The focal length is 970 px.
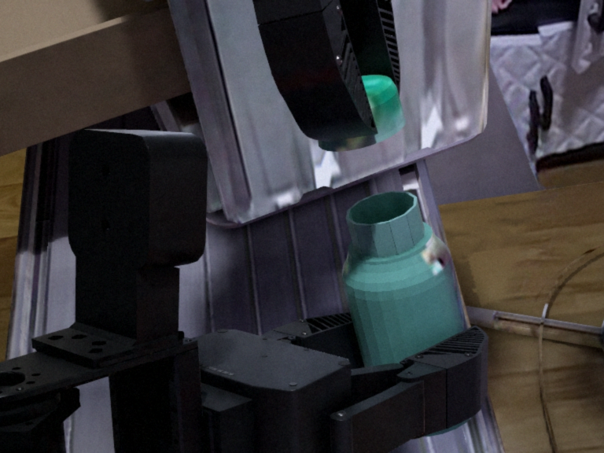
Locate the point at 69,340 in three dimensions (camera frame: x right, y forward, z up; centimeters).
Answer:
(-8.3, 34.3, -4.1)

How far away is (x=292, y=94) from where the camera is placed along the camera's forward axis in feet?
1.268

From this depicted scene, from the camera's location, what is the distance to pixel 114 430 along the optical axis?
37.7 cm

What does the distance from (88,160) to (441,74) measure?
0.459 meters

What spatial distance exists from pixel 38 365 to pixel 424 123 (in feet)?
1.714

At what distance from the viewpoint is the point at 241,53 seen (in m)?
0.661

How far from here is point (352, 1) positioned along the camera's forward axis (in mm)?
428

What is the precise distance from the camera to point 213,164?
73.6cm

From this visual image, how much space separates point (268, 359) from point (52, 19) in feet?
1.605

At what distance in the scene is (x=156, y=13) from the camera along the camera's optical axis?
66.5 centimetres

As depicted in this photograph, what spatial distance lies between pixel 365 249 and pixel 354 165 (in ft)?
1.139

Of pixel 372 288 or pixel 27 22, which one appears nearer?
pixel 372 288

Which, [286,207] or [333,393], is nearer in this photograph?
[333,393]

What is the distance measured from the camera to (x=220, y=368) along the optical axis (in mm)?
383

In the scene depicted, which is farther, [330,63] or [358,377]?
[358,377]

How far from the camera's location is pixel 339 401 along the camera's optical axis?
0.382m

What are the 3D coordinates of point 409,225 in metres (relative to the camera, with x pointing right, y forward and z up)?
(0.049, 0.442, 0.001)
